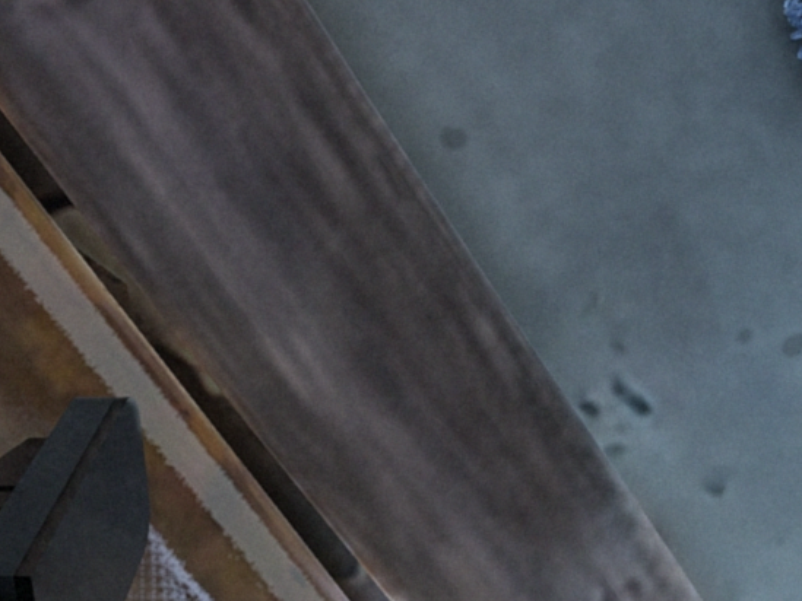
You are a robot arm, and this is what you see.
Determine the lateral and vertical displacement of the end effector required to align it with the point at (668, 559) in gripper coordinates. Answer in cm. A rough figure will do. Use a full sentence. It's 7 centimeters to the right and 12 centimeters down in the gripper's frame.
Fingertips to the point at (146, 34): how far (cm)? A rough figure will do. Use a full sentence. Measured from the fingertips, the point at (146, 34) is 13 centimeters away.
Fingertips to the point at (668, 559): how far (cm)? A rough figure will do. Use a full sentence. Measured from the fingertips, the point at (668, 559) is 19 centimeters away.
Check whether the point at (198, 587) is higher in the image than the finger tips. No.
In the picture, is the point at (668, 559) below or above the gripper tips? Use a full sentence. In the picture, the point at (668, 559) is below the gripper tips.
